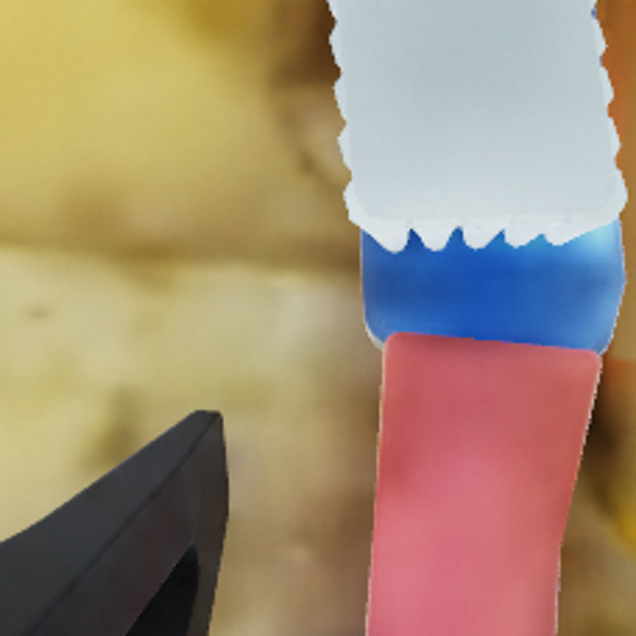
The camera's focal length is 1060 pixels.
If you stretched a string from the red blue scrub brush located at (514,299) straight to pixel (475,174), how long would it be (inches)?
1in
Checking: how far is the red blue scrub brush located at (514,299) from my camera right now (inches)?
5in
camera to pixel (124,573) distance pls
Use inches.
3in
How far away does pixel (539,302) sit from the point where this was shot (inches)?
5in
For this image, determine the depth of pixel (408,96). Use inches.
4in
